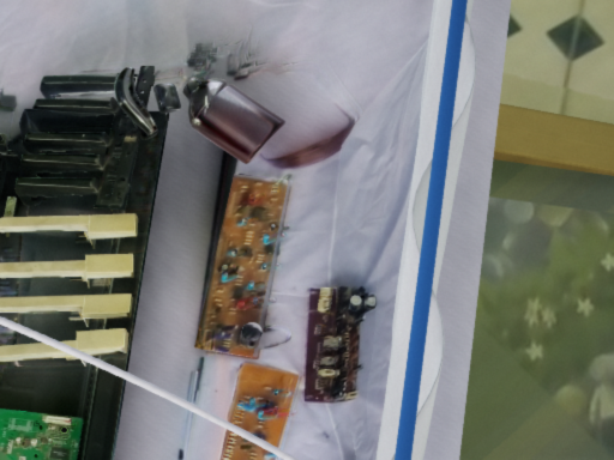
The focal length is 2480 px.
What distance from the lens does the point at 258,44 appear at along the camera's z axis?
8.668 ft

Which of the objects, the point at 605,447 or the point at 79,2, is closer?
the point at 79,2

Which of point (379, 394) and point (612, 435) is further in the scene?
point (612, 435)

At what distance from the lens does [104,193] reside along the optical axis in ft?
8.14

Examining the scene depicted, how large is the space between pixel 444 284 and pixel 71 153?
16.15 inches

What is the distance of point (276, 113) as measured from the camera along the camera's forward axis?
2.60 metres

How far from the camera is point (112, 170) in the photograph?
2.49 m

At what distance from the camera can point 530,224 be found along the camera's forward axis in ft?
10.52

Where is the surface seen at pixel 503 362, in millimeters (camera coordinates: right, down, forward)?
(247, 167, 3115)

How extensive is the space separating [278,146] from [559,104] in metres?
0.79

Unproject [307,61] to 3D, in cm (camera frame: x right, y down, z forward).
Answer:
(0.1, -17.9, 263.3)

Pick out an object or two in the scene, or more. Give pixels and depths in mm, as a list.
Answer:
- black parallel slats [107,83]: 2541 mm
- dark purple circuit board [318,389]: 2447 mm
- purplish-brown cylinder [227,112]: 2512 mm
- long brown circuit board [240,270]: 2505 mm

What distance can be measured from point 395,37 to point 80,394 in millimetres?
531

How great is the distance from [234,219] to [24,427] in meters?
0.31

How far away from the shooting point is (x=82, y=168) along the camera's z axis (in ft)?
8.21

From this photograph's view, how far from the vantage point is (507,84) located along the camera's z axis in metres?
3.28

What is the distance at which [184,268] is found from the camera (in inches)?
98.83

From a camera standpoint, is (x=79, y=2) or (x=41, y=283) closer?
(x=41, y=283)
